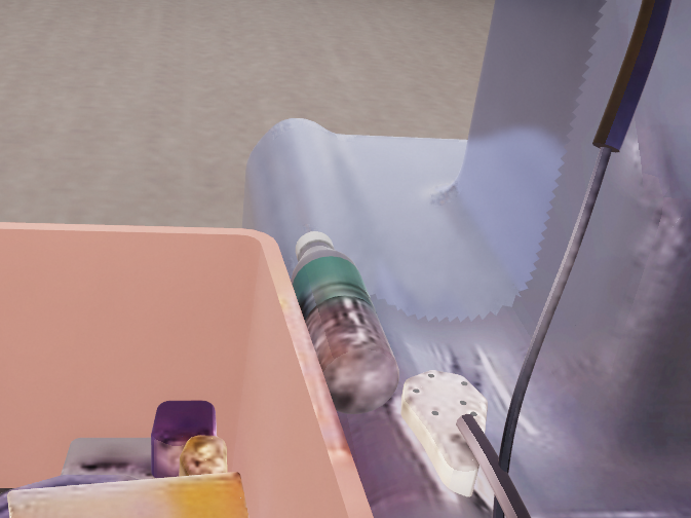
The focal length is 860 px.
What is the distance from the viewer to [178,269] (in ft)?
1.986

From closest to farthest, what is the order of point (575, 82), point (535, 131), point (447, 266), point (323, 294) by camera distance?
point (323, 294) < point (575, 82) < point (535, 131) < point (447, 266)

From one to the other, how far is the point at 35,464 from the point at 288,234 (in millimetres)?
273

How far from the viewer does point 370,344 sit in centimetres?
47.8

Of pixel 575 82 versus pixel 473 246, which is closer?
pixel 575 82

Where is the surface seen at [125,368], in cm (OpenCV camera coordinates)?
(-16.5, 8.2, 62.9)

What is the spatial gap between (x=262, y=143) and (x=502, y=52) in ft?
1.007

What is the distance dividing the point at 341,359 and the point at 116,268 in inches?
8.18

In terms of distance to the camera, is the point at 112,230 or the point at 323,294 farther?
the point at 112,230

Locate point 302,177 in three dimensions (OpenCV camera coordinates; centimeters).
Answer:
(-4.0, -7.4, 78.5)

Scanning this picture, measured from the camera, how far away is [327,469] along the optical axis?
0.413 metres

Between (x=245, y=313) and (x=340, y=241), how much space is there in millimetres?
102

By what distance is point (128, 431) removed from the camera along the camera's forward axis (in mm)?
651

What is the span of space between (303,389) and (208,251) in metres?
0.176

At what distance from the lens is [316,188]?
0.761m

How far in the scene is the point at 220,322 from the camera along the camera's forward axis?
2.060ft

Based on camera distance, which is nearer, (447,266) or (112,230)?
(112,230)

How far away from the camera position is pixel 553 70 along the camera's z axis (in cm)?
60.1

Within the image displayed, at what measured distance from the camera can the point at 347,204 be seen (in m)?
0.752

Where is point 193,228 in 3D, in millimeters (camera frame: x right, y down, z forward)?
(-108, -21, 603)

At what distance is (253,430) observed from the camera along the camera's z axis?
59.4cm

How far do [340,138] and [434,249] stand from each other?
9.92 inches

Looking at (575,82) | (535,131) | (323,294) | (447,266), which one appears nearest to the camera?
(323,294)
